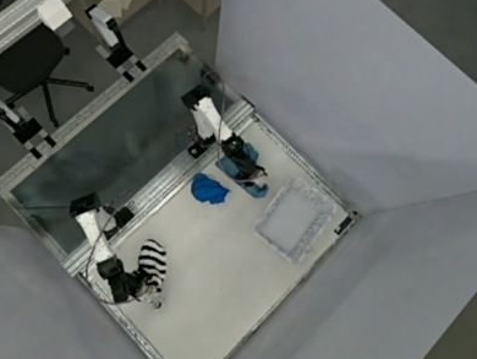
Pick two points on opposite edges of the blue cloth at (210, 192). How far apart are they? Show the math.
Physical size ≈ 17.7 cm
Edge pixels: (192, 182), (224, 200)
Apparent size = √((224 − 192)² + (200 − 182)²) = 37 px
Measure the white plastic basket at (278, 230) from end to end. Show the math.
Physical size ≈ 35.2 cm
Edge pixels: (272, 248), (316, 190)
Apparent size = √((316 − 272)² + (248 − 190)²) = 73 px
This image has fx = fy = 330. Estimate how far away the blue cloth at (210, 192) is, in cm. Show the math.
Distance = focal length × physical size / apparent size = 330 × 17.7 / 37 = 157.9 cm
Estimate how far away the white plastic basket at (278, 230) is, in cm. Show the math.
Distance = focal length × physical size / apparent size = 330 × 35.2 / 73 = 159.1 cm
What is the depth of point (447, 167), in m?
1.044
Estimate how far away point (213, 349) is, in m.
1.504
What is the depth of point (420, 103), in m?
0.946
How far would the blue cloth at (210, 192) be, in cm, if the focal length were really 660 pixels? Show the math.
Distance = focal length × physical size / apparent size = 660 × 17.7 / 37 = 315.7 cm
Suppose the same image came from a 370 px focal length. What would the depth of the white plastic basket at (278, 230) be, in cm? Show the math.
Distance = focal length × physical size / apparent size = 370 × 35.2 / 73 = 178.4 cm
